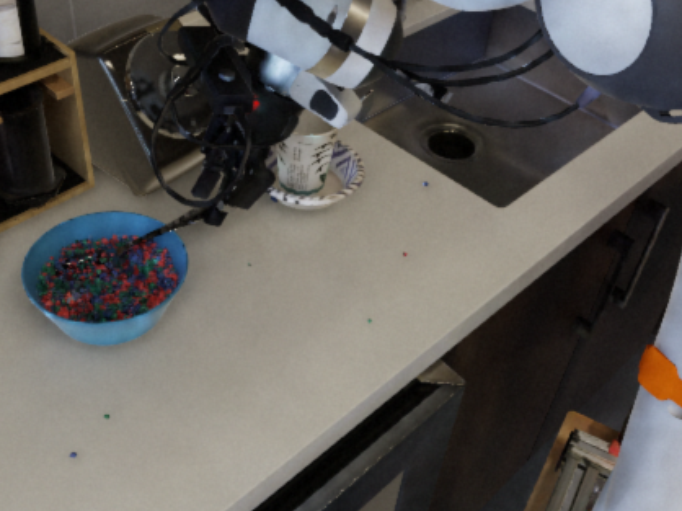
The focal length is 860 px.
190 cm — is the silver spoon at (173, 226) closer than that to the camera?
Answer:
Yep.
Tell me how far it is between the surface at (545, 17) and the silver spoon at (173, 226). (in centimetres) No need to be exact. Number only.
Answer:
61
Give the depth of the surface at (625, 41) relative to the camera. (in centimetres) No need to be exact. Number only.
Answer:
41
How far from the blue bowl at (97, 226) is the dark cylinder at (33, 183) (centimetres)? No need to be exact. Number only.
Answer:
11
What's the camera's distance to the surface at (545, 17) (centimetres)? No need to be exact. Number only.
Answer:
45
